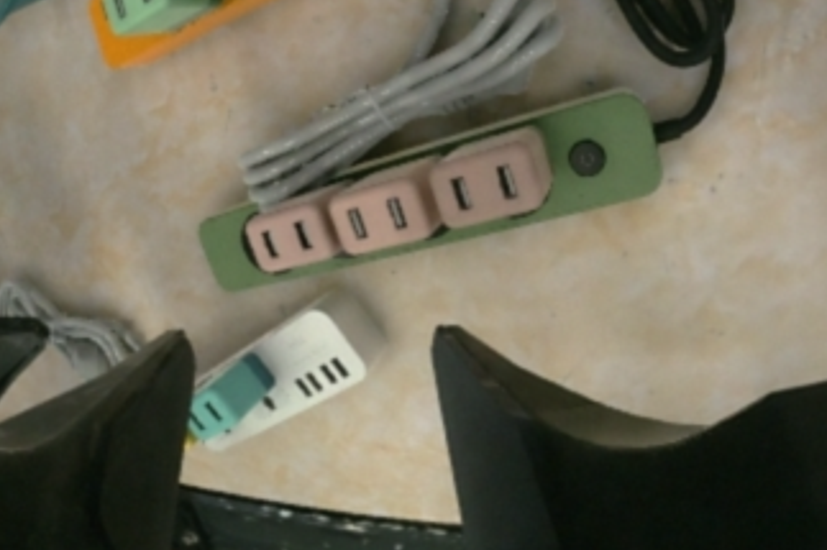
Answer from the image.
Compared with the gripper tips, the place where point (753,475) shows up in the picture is lower.
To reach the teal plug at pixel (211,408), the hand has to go left.
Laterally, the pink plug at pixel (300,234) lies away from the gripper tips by 0.7 cm left.
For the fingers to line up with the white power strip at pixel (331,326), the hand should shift 0.5 cm right.
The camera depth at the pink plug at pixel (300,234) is 26.2 cm.
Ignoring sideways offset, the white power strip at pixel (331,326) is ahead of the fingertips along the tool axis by 10.5 cm.
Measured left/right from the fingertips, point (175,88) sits 8.8 cm left.
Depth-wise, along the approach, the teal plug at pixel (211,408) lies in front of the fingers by 7.3 cm.
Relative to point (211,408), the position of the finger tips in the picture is higher.
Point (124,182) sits 30.5 cm from the gripper's fingertips.
